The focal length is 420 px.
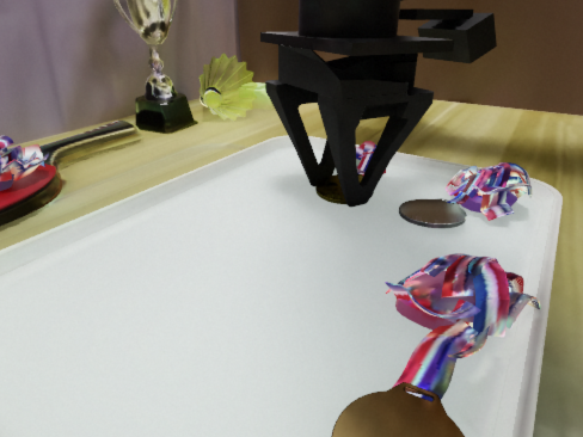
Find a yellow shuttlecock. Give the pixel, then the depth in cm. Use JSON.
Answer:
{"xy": [228, 99], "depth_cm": 53.1}

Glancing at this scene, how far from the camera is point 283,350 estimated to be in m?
0.160

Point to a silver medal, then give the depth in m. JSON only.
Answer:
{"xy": [484, 198], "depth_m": 0.257}

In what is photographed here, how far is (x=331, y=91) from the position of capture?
211 mm

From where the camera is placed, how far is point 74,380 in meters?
0.146

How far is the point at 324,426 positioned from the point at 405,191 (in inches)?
7.74

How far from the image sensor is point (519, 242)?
23.4 cm

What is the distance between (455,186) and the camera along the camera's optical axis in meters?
0.285

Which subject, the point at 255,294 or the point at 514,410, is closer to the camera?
the point at 514,410

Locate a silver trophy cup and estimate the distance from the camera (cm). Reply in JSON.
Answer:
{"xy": [146, 16], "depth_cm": 39.0}

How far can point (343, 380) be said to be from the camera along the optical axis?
0.148 meters

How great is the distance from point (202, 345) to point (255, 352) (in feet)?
0.068

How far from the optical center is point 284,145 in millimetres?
377

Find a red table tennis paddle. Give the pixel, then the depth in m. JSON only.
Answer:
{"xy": [41, 191], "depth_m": 0.274}

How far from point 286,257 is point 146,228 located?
0.087 meters

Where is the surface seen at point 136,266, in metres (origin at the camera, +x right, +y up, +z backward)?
(-0.077, -0.024, -0.208)

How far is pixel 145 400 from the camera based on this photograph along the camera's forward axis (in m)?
0.139

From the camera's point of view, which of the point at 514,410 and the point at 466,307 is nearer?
the point at 514,410

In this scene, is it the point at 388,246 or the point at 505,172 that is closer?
the point at 388,246

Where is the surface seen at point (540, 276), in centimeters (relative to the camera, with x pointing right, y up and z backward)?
(11.0, -2.6, -18.8)

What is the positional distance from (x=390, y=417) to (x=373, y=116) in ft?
0.516
